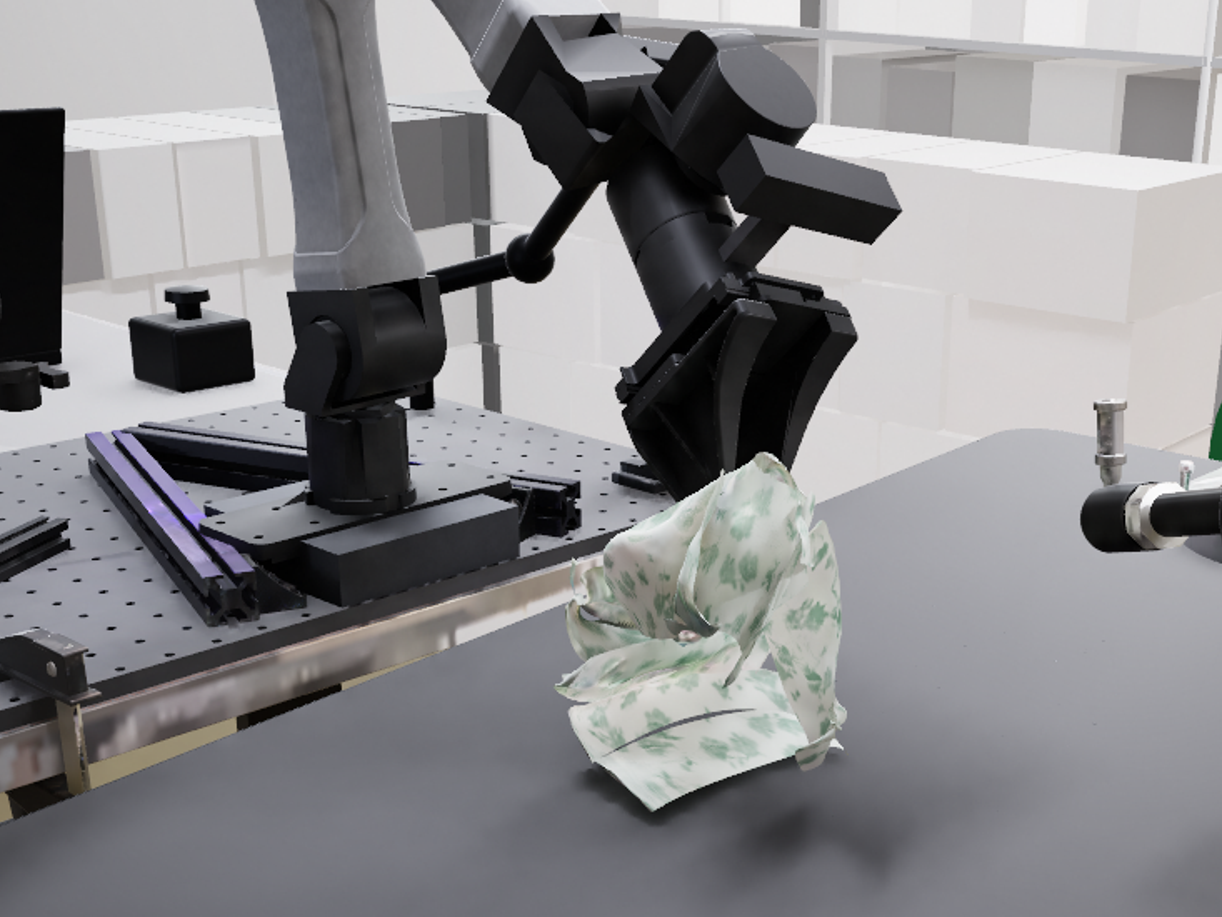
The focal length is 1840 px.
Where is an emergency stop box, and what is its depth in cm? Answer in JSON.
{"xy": [194, 344], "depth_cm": 162.7}
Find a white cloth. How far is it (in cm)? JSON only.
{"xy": [682, 581], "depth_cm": 84.6}
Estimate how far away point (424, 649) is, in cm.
114.6
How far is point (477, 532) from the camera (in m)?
1.166
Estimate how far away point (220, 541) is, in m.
1.112
